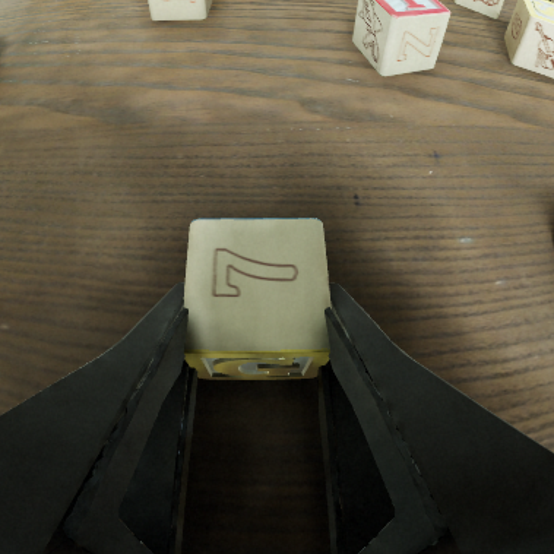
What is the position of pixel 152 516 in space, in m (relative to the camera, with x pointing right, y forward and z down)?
(-0.024, 0.074, 0.050)

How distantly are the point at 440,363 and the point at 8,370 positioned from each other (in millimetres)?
121

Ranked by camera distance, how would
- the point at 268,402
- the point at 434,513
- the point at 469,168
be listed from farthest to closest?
the point at 469,168 → the point at 268,402 → the point at 434,513

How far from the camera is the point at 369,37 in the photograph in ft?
0.50

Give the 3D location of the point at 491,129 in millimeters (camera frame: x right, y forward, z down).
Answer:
(89, 148, -56)

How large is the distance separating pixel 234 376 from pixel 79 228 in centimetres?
6.9

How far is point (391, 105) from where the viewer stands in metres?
0.15

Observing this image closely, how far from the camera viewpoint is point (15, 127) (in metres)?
0.14

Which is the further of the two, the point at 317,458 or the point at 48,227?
the point at 48,227

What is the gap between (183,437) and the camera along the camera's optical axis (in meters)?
0.08

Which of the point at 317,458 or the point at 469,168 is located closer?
the point at 317,458

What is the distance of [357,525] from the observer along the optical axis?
0.248 feet

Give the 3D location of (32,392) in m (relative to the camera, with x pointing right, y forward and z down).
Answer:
(-0.066, 0.101, 0.036)

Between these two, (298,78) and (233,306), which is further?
(298,78)

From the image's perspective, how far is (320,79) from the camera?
156 mm

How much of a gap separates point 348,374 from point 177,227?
7.8 cm

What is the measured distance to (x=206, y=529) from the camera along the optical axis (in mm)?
90

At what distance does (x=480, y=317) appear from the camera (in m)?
0.12

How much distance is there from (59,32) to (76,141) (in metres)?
0.09

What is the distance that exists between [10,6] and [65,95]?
129 mm

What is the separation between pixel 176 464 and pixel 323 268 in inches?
2.03

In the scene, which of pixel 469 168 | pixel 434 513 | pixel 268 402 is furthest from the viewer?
pixel 469 168

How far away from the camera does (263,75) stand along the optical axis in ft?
0.51
